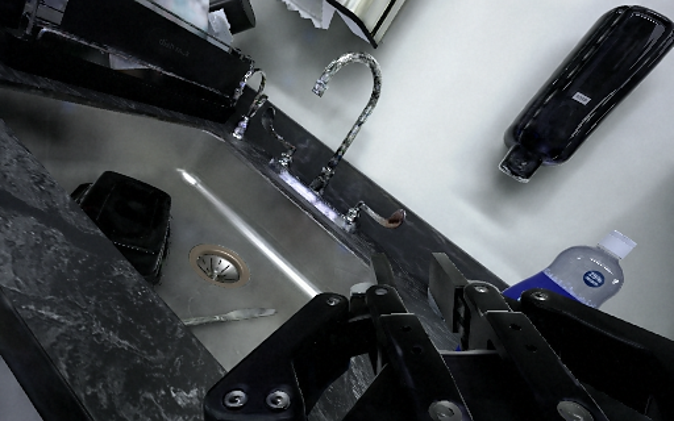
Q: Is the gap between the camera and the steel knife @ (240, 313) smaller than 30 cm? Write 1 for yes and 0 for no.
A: 0
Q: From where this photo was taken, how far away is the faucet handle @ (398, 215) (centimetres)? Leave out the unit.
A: 61.7
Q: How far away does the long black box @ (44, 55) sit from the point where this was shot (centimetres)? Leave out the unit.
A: 44.3
